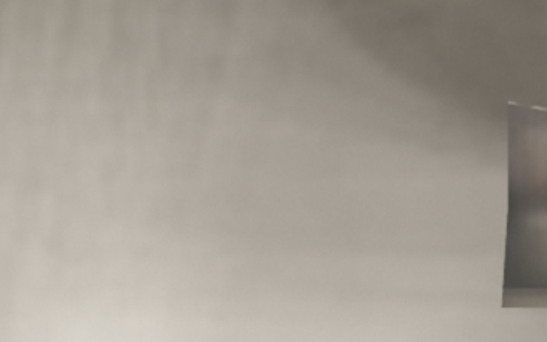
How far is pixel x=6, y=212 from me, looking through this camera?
11.3 centimetres.
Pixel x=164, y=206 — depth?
11.4 centimetres.
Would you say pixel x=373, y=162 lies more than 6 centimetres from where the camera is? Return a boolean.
True
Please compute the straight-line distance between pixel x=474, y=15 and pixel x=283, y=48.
2.1 centimetres.
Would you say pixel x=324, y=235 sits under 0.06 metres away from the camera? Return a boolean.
False
